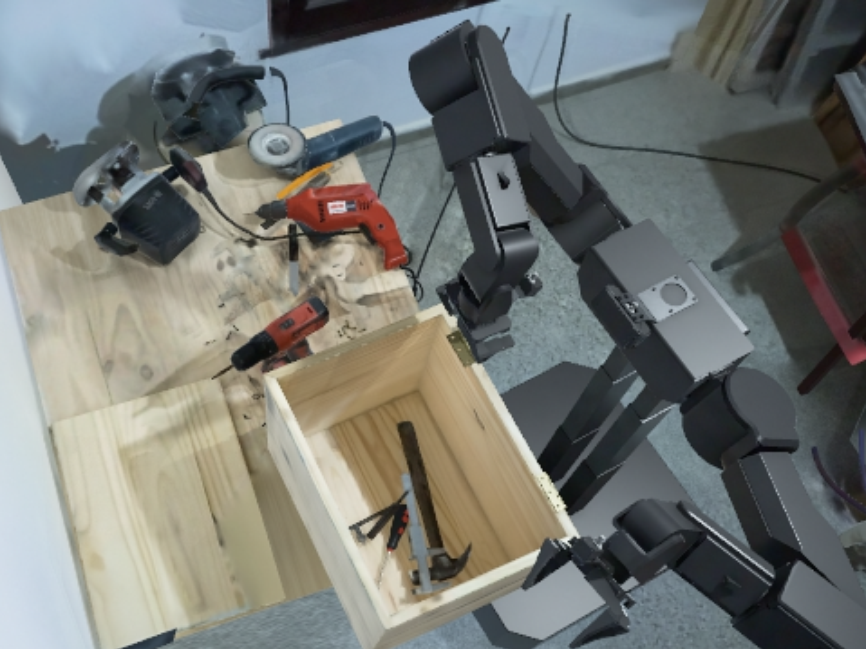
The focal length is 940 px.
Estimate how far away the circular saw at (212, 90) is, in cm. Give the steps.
Actual span ≈ 23.1 cm
Opposite edges: (170, 126), (243, 65)
Span in pixels = √((243 - 170)² + (126 - 65)²) = 95 px
Depth = focal length · actual span / span in pixels = 940 · 23.1 / 95 = 228.6 cm
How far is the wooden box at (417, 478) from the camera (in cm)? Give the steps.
Actual span ≈ 49.2 cm
Opposite edges: (352, 339), (478, 608)
Span in pixels = √((478 - 352)² + (608 - 339)²) = 297 px
Depth = focal length · actual span / span in pixels = 940 · 49.2 / 297 = 155.7 cm
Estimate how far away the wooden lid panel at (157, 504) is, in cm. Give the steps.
Actual span ≈ 47.2 cm
Opposite edges: (127, 401), (194, 628)
Span in pixels = √((194 - 127)² + (628 - 401)²) = 237 px
Depth = focal length · actual span / span in pixels = 940 · 47.2 / 237 = 187.2 cm
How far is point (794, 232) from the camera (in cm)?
265.5
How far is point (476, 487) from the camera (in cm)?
178.2
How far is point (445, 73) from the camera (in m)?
1.263
